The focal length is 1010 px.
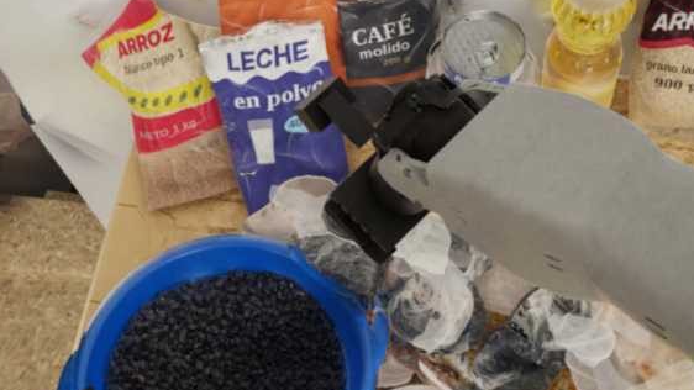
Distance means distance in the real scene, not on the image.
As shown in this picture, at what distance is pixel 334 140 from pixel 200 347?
26.0 centimetres

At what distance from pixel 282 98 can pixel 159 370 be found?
0.30m

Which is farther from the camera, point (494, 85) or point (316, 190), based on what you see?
point (316, 190)

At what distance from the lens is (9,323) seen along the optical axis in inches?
74.64

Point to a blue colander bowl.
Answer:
(285, 270)

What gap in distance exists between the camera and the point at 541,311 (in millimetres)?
882

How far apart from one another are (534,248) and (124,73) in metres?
0.64

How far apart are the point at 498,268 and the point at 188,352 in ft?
0.99

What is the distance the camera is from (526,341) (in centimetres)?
88.8

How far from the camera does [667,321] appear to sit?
0.53 metres

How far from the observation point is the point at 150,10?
110.3cm

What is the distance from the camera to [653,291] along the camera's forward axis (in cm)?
52.6

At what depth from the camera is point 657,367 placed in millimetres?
885

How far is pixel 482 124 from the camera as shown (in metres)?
0.63

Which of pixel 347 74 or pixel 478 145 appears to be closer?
pixel 478 145

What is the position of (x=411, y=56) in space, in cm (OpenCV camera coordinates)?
(6.9, -14.8, 107.2)

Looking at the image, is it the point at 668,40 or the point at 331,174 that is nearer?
the point at 668,40

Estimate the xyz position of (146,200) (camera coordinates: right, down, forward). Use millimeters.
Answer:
(-215, 6, 1087)
